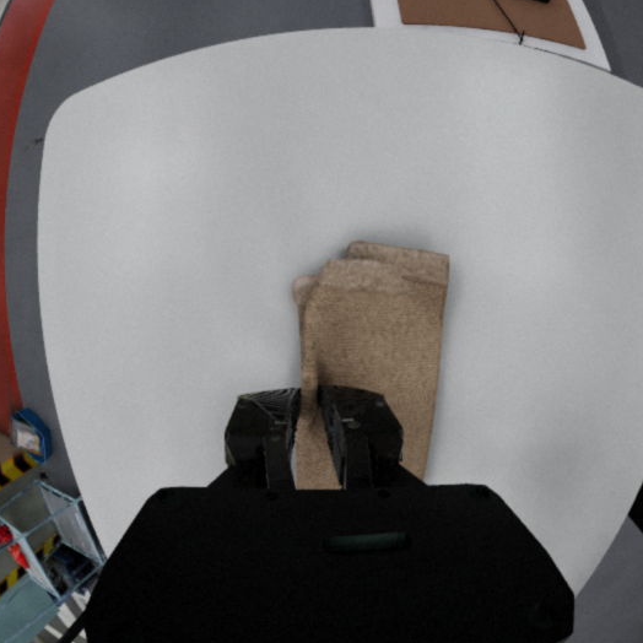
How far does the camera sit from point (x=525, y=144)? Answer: 17.7 centimetres
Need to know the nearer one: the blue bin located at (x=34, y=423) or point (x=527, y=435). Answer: point (x=527, y=435)
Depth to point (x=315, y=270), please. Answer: 20.9 centimetres
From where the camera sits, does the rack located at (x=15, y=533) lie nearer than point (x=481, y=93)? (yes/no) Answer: no
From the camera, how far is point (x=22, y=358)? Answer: 127.4 centimetres
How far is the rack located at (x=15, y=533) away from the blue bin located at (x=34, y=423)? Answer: 61.5 centimetres
